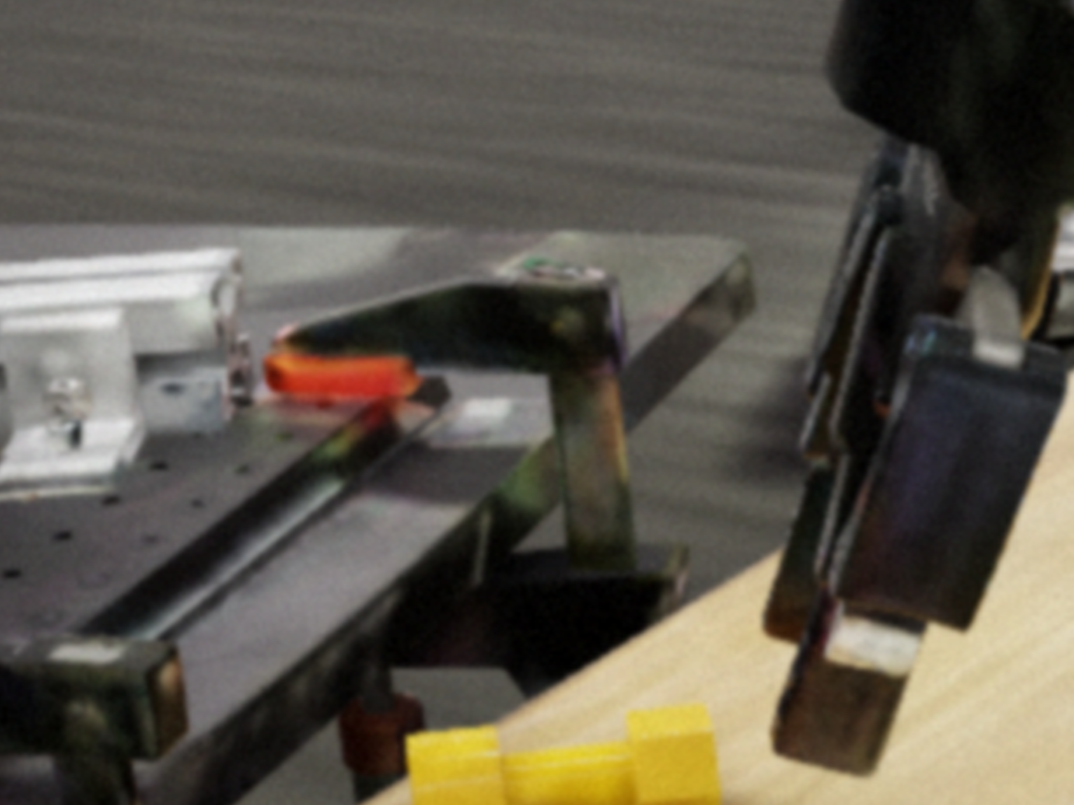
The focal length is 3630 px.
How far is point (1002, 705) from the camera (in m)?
0.841
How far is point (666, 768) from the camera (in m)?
0.783
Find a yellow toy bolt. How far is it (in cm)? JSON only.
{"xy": [631, 771], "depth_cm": 78.6}
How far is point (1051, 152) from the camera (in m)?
0.652
